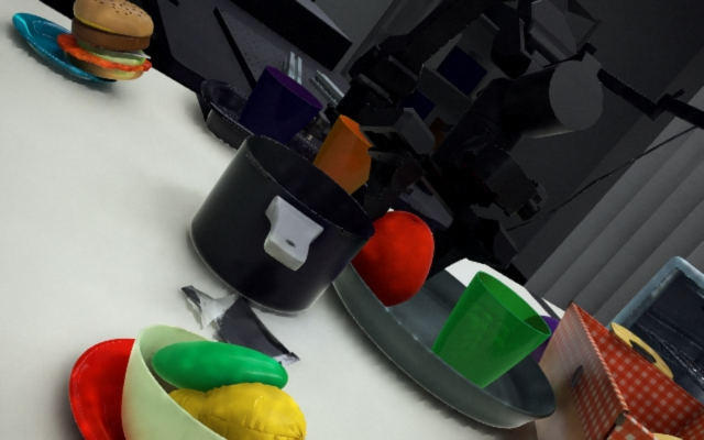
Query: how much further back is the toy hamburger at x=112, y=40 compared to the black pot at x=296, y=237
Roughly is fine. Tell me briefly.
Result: 19 cm, approximately.
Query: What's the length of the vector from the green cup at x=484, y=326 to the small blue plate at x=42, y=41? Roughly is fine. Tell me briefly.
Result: About 46 cm apart.
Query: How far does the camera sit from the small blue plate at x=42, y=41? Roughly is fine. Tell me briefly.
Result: 62 cm.
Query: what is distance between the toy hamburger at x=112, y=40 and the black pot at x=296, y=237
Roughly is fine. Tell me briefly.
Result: Around 30 cm.
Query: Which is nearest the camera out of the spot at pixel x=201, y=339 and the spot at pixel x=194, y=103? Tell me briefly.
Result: That would be the spot at pixel x=201, y=339.
